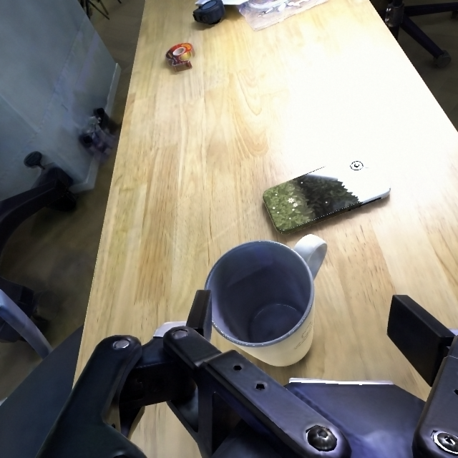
What advance is still needed to bring the fingertips level with the white mug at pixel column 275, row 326 in inches? Just the number. Answer: 6
What is the remaining forward travel for the fingers to reach the spot at pixel column 203, row 227 in inches? Just the number. Answer: 11
Verify: TCP axis passes within 1 inch of the spot at pixel column 203, row 227. True or false? Answer: False.
What move in the plane perpendicular to the gripper's axis makes the tool tip face the spot at pixel column 119, row 311 head-on in inches? Just the number. Count right and down as positive. Answer: (-7, +5)
What distance separates the spot at pixel column 119, row 311 from the camera in inches? Just the number. Answer: 16
How far must you still advance to be level with the spot at pixel column 274, row 359 in inches? Just the number. Answer: 3
Within 2 inches, is the end effector aimed at the white mug? True or false? Answer: False.
